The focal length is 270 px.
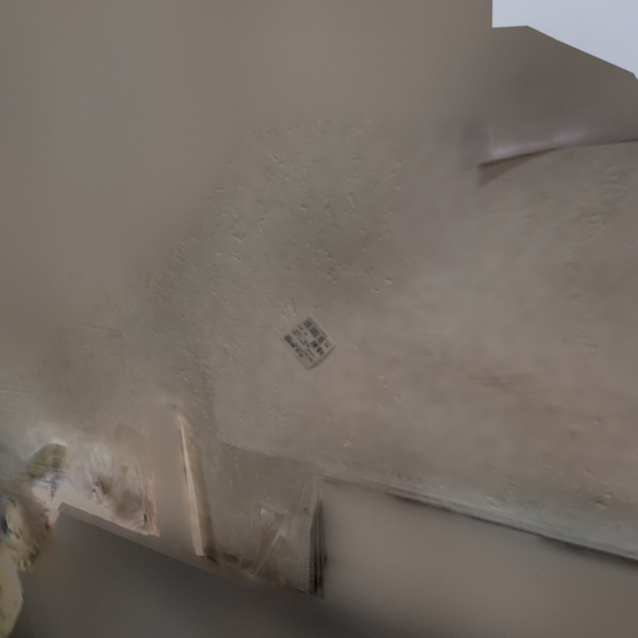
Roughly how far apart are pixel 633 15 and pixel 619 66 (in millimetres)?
24

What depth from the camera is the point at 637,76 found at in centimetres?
15.7

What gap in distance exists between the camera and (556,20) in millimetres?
163

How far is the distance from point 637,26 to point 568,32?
32 mm

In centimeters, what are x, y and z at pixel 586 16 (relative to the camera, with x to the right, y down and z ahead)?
(15.6, -17.7, 15.9)

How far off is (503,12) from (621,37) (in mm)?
67

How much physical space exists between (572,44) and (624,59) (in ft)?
0.096

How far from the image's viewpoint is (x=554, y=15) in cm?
16.3

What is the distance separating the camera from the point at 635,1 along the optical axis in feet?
0.497

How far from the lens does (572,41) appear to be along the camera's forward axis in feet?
0.533

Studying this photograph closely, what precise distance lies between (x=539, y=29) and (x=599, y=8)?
0.094ft

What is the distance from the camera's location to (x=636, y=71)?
0.157 metres

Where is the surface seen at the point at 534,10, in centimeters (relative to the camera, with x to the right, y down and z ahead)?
(13.1, -18.8, 16.5)

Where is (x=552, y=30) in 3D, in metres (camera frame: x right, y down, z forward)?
(0.142, -0.175, 0.164)

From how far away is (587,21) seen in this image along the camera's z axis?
0.159 meters

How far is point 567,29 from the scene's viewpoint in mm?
162

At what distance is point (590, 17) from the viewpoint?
15.8 cm

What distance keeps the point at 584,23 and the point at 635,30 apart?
1.03 inches
